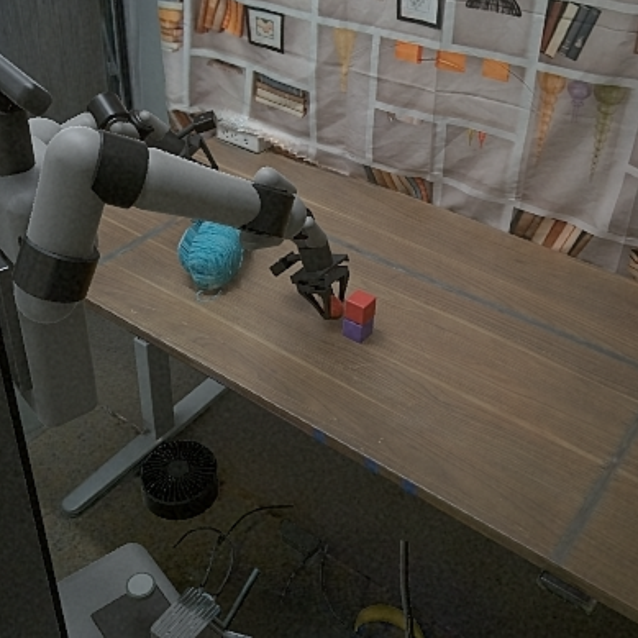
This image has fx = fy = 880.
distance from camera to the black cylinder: 2.36 m
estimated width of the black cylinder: 0.20 m
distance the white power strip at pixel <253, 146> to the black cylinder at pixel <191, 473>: 0.89 m
